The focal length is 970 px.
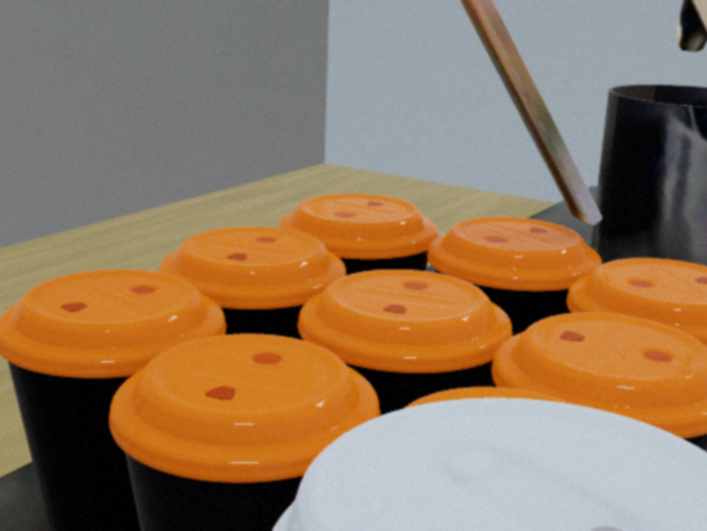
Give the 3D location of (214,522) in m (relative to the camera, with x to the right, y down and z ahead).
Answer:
(-0.043, 0.078, 0.296)

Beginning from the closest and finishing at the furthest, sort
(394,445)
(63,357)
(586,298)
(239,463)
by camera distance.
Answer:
1. (394,445)
2. (239,463)
3. (63,357)
4. (586,298)

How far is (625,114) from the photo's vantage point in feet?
2.132

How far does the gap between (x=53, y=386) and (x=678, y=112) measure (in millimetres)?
438

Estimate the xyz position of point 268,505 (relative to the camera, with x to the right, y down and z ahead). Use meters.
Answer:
(-0.026, 0.073, 0.294)

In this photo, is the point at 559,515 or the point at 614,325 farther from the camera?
the point at 614,325

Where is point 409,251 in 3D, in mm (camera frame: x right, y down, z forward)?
(29, -7, 507)

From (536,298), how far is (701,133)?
227 mm

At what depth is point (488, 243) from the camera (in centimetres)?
48.2

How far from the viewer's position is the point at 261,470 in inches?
11.22

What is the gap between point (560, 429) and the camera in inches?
7.42

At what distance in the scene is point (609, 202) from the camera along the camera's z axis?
2.212ft

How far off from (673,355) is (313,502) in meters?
0.229

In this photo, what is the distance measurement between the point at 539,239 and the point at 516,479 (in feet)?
1.092

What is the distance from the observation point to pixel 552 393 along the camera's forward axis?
0.332 m

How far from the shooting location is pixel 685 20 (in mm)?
494

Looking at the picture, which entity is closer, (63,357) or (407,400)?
(63,357)

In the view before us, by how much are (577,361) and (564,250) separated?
140mm

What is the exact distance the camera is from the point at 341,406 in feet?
1.011

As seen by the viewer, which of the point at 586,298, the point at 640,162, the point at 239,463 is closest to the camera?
the point at 239,463

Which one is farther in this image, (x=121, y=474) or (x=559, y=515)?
(x=121, y=474)

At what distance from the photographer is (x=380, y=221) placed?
516mm

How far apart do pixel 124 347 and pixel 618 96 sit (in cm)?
42.6
